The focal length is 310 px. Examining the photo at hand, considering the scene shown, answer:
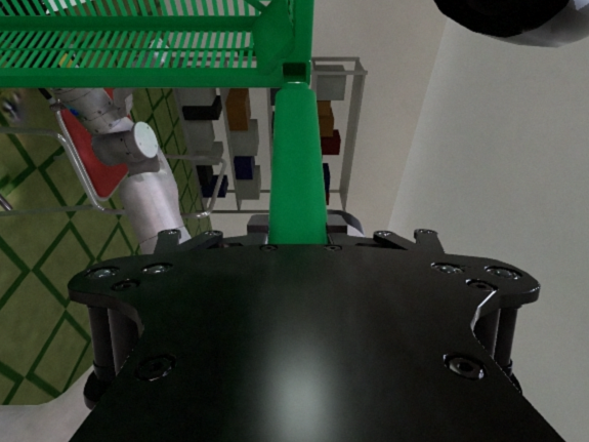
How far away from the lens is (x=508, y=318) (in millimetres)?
62

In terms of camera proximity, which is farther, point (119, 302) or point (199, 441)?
point (119, 302)

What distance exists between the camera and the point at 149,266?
66mm

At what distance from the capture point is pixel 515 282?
0.192 ft

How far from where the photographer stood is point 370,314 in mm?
48

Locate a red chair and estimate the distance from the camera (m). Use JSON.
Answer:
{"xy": [86, 162], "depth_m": 1.038}

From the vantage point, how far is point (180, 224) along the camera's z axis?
1.683 ft

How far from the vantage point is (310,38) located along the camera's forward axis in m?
0.181

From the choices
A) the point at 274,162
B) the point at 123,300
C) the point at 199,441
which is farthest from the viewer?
the point at 274,162

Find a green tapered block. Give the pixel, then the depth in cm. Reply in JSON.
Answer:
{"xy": [301, 133], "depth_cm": 14.6}

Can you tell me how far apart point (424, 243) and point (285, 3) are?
0.188 m

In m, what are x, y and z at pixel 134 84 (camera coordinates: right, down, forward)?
(-0.107, -0.091, 0.202)

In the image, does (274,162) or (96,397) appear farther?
(274,162)

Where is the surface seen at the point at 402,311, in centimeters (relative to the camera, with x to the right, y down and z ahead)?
(1.6, 1.4, 4.8)

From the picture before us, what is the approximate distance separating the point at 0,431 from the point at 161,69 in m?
0.219

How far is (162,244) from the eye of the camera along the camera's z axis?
3.57 inches

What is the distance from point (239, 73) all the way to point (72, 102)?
0.350 m

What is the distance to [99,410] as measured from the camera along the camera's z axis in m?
0.030
